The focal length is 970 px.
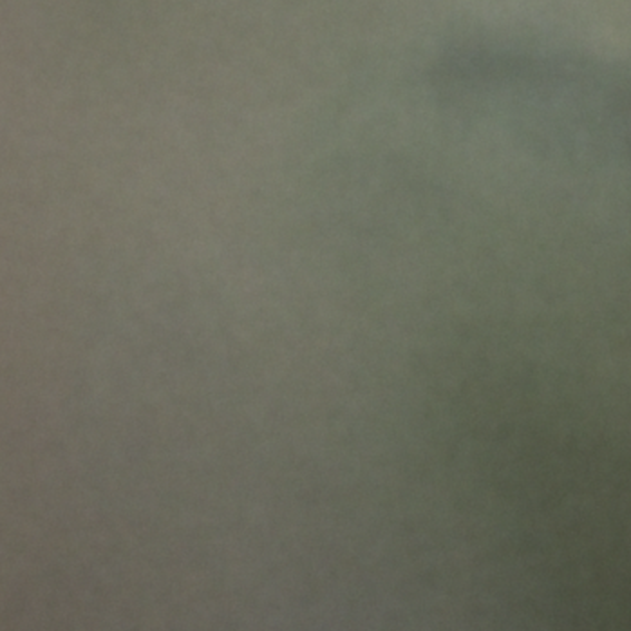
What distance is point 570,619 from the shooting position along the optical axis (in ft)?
0.218

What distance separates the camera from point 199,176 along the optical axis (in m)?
0.066

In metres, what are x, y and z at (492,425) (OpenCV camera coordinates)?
(0.012, 0.007, 0.066)

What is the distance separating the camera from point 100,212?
0.067 m

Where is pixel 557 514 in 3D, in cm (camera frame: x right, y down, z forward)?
(1.7, 1.4, 6.6)

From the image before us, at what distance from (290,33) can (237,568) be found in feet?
0.119

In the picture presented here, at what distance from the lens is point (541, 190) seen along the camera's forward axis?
0.064 meters

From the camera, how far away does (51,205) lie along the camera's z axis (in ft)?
0.219

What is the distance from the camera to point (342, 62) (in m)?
0.064

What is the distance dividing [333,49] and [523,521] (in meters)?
0.034

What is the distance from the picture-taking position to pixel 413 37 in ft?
0.209

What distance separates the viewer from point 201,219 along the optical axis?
6.6cm

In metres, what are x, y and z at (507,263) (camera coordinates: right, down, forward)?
(0.013, -0.004, 0.065)

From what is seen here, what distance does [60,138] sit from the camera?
66 millimetres
